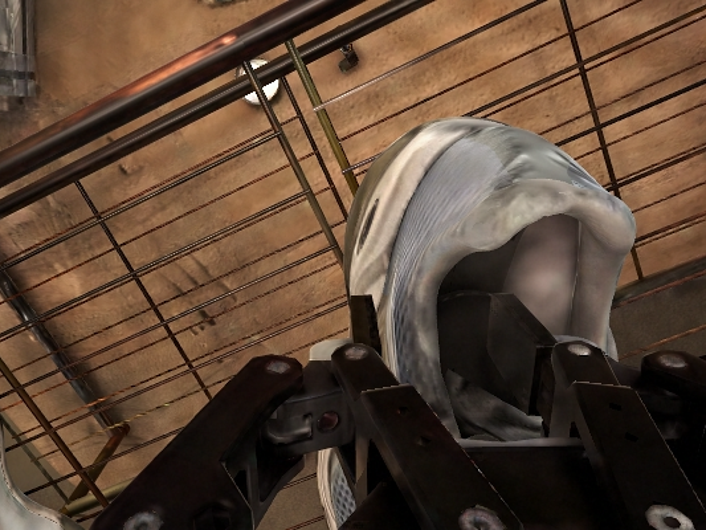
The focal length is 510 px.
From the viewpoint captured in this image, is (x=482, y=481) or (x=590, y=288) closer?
(x=482, y=481)

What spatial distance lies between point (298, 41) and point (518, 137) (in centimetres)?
39.2

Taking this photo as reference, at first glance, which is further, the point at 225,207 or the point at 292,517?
the point at 292,517

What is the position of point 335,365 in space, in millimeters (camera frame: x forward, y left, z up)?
(119, 4, -23)

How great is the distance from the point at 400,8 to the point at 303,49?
0.245ft

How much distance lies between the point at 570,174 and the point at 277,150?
41.8cm

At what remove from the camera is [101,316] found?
59.0 centimetres

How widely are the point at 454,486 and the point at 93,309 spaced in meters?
0.60

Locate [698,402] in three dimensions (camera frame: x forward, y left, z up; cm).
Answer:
(11.2, -7.3, -2.9)

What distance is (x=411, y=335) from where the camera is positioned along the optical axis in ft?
0.58

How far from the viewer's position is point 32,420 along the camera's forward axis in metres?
0.63

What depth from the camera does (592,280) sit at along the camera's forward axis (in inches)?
6.90

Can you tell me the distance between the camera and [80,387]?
59.2 centimetres

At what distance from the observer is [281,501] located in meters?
1.62

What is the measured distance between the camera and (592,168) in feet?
1.84

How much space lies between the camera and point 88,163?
0.39m

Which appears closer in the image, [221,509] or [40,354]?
[221,509]

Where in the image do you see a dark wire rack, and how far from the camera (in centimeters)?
[174,73], 21.7 centimeters
